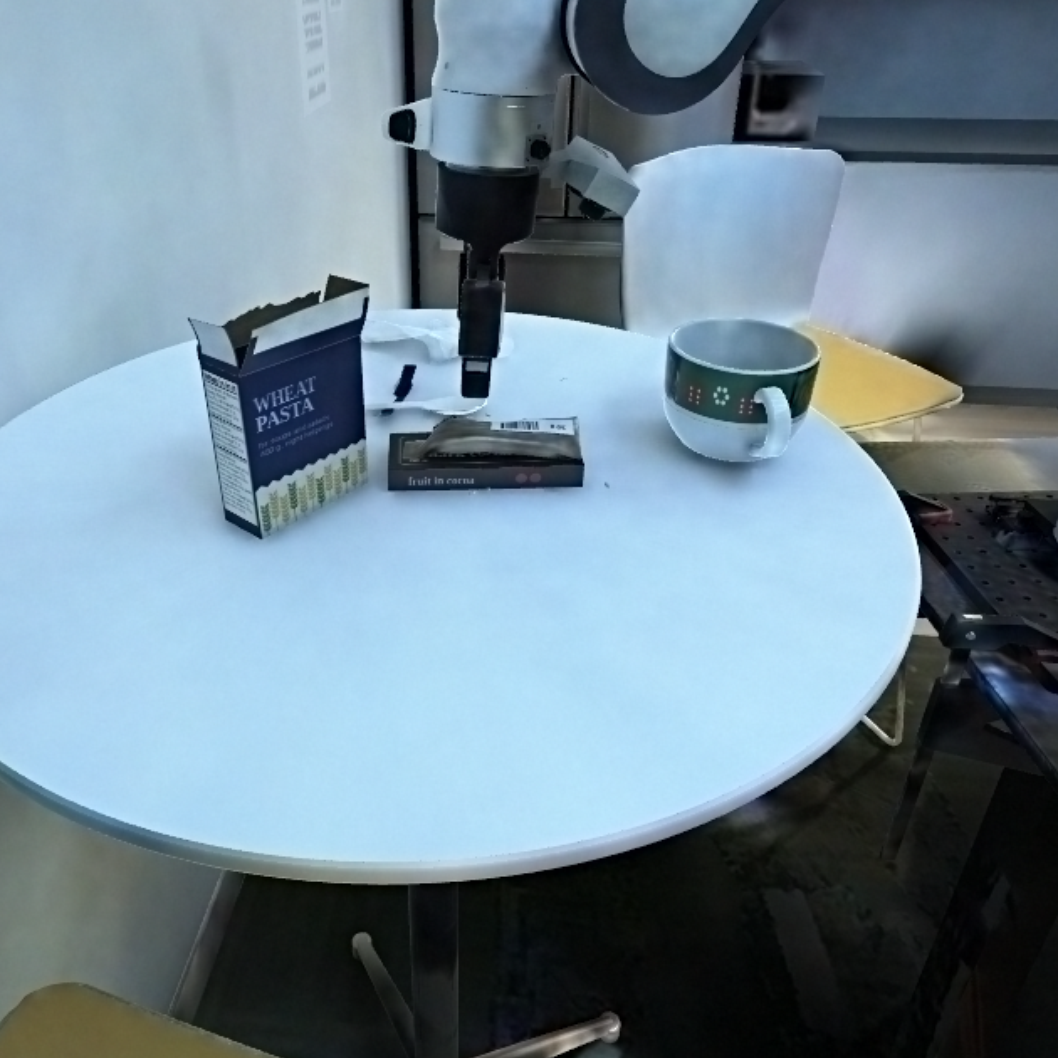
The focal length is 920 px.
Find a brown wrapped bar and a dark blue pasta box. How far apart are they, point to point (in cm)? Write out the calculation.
Brown wrapped bar: at (466, 440), depth ≈ 72.2 cm
Dark blue pasta box: at (252, 397), depth ≈ 62.3 cm
Difference in the image plane ≈ 14.8 cm
Depth difference = 72.2 − 62.3 = 9.9 cm
Total distance = √(difference in the image plane² + depth difference²) = √(14.8² + 9.9²) = 17.8 cm
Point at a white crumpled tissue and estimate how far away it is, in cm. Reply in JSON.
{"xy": [439, 341], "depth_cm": 94.5}
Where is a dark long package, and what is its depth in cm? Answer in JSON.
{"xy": [424, 472], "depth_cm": 71.9}
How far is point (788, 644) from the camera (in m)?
0.565
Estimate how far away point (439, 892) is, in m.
0.987
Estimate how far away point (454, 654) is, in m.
0.559
